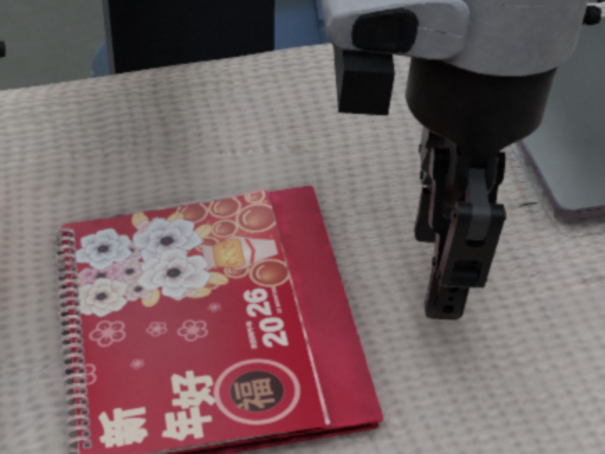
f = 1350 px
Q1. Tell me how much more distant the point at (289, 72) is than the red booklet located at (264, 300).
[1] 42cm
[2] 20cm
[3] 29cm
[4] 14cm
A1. [2] 20cm

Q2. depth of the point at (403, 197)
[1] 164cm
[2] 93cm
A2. [2] 93cm

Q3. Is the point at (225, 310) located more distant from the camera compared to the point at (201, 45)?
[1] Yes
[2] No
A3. [2] No

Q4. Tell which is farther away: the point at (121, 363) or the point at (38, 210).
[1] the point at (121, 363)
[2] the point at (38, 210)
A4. [2] the point at (38, 210)

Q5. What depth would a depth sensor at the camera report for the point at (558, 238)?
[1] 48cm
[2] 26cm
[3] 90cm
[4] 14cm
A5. [3] 90cm

